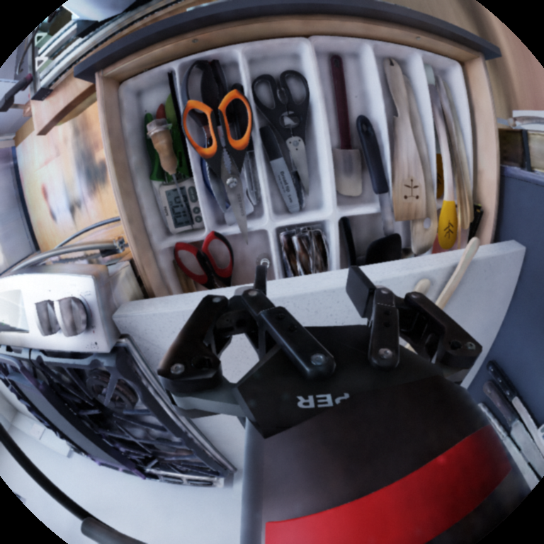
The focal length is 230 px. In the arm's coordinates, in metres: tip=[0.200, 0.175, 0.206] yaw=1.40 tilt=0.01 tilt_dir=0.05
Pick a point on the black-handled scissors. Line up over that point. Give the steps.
Black-handled scissors: at (292, 108)
Going straight down, the gripper lands at: (286, 219)
Offset right in the image ≈ 0.006 m
Offset up in the image ≈ 0.165 m
Image right, in the arm's axes = (cos(yaw), sin(yaw)) = (cos(1.40), sin(1.40)) = (0.170, 0.985)
Image up, in the arm's axes = (-sin(yaw), cos(yaw)) = (-0.985, 0.170)
Move = offset right × image right + offset up × image up = 0.006 × (0.170, 0.985) + 0.165 × (-0.985, 0.170) = (-0.162, 0.034) m
Target = tip + move = (0.200, 0.175) + (-0.162, 0.034) = (0.038, 0.209) m
Distance to move = √((-0.162)² + 0.034²) = 0.166 m
Lined up to begin with (within 0.02 m)? 0.166 ≥ 0.02, so no
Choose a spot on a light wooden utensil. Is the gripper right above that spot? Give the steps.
Light wooden utensil: at (440, 301)
Going straight down, the gripper lands at: (286, 219)
Offset right in the image ≈ 0.200 m
Offset up in the image ≈ -0.067 m
Image right, in the arm's axes = (cos(yaw), sin(yaw)) = (cos(1.40), sin(1.40)) = (0.170, 0.985)
Image up, in the arm's axes = (-sin(yaw), cos(yaw)) = (-0.985, 0.170)
Move = offset right × image right + offset up × image up = 0.200 × (0.170, 0.985) + (-0.067) × (-0.985, 0.170) = (0.100, 0.186) m
Target = tip + move = (0.200, 0.175) + (0.100, 0.186) = (0.300, 0.361) m
Distance to move = √(0.100² + 0.186²) = 0.211 m
Lined up (within 0.02 m)? 0.211 ≥ 0.02, so no
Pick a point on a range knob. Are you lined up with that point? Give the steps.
Range knob: at (71, 311)
Going straight down, the gripper lands at: (286, 219)
Offset right in the image ≈ -0.289 m
Offset up in the image ≈ -0.071 m
Image right, in the arm's axes = (cos(yaw), sin(yaw)) = (cos(1.40), sin(1.40)) = (0.170, 0.985)
Image up, in the arm's axes = (-sin(yaw), cos(yaw)) = (-0.985, 0.170)
Move = offset right × image right + offset up × image up = -0.289 × (0.170, 0.985) + (-0.071) × (-0.985, 0.170) = (0.021, -0.297) m
Target = tip + move = (0.200, 0.175) + (0.021, -0.297) = (0.221, -0.122) m
Distance to move = √(0.021² + (-0.297)²) = 0.298 m
Lined up (within 0.02 m)? 0.298 ≥ 0.02, so no
